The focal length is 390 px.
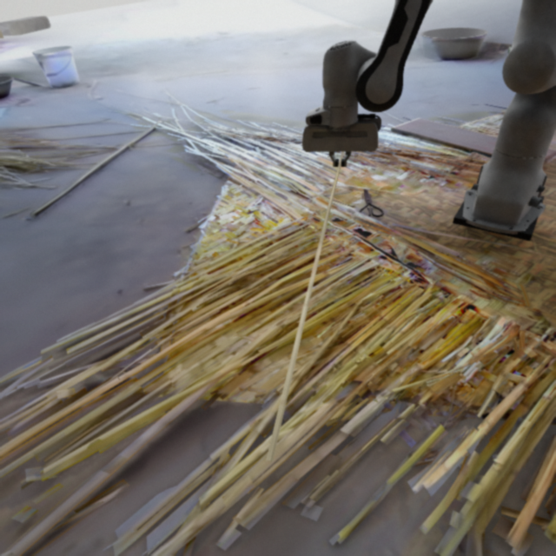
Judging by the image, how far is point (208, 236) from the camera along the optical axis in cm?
109.6

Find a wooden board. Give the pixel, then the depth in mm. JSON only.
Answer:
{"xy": [435, 134], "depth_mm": 1496}

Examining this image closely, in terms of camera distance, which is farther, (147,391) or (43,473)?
(147,391)

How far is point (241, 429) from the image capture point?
63.5 cm

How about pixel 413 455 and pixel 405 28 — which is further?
pixel 405 28

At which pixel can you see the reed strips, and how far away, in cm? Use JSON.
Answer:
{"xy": [407, 235], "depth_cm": 99.9}

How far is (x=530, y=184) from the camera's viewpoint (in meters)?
0.90

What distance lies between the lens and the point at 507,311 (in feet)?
2.61

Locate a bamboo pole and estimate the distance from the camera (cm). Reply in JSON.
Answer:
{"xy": [111, 158], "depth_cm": 159.4}

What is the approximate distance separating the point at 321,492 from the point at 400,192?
0.93 meters

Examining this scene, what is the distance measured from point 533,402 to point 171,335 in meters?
0.65

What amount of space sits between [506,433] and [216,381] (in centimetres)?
46.4

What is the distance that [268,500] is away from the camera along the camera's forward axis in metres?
0.54

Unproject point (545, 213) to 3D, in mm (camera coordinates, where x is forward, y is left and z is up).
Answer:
(1063, -721, 175)

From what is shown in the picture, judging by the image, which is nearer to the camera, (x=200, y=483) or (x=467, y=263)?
(x=200, y=483)

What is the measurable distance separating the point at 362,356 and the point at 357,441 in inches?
6.17

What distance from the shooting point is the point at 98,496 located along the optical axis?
585mm

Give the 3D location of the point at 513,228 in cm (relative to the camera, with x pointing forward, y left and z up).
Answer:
(91.1, -54.6, 11.4)

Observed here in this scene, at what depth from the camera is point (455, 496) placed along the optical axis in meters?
0.52

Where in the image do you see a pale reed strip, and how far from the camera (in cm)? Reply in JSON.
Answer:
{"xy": [292, 360], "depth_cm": 55.7}

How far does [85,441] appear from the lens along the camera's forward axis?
0.65 metres

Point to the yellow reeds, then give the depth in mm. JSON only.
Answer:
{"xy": [99, 441], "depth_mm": 619}
